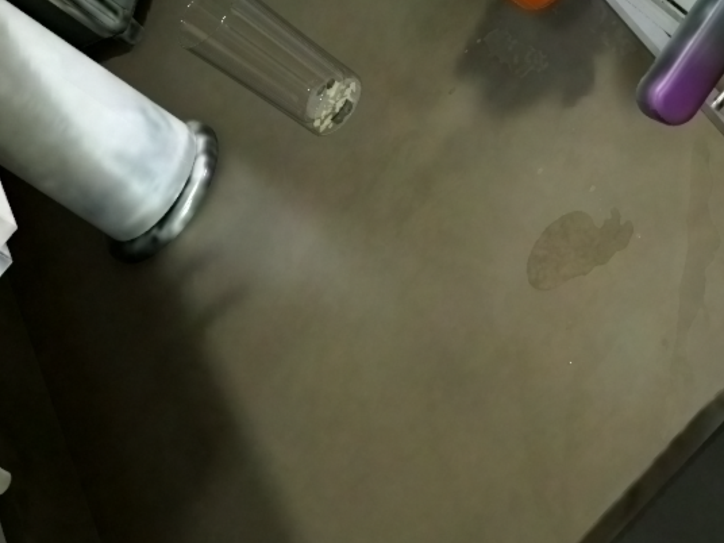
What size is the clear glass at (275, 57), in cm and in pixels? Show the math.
True size ≈ 17.1 cm
Edge pixels: (191, 1), (354, 110)
Size in the image = √((354 - 191)² + (110 - 1)²) = 196 px
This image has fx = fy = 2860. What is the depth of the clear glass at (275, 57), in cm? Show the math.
Distance from the camera = focal length · true size / size in the image = 2860 · 17.1 / 196 = 249.5 cm
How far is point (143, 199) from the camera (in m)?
2.594
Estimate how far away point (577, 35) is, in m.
2.281
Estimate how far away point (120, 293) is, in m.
2.629
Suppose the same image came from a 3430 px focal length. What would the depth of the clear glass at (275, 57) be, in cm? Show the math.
Distance from the camera = focal length · true size / size in the image = 3430 · 17.1 / 196 = 299.3 cm
